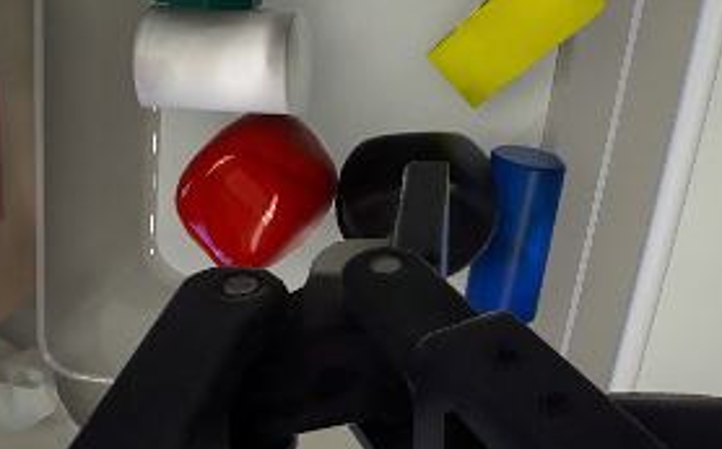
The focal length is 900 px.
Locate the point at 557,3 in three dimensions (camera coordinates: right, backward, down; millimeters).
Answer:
(66, -294, -74)

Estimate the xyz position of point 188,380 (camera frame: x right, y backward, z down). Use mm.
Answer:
(-18, -101, 17)

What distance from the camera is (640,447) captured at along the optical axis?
81 millimetres

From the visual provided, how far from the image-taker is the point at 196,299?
11.5 cm

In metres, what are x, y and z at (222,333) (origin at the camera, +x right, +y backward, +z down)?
(-0.016, -0.109, 0.013)

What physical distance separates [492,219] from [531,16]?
7.1 cm

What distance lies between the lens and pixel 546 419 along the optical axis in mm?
85

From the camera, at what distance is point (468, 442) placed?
10.3 centimetres

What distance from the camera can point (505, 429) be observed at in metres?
0.086

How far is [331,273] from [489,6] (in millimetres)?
199

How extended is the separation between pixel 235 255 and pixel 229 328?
8.20 inches

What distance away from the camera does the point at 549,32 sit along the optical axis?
0.301 meters

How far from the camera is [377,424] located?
0.418 feet

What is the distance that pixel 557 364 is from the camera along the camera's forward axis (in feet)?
0.305

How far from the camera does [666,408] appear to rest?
0.097 m

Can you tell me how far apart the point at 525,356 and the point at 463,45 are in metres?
0.239
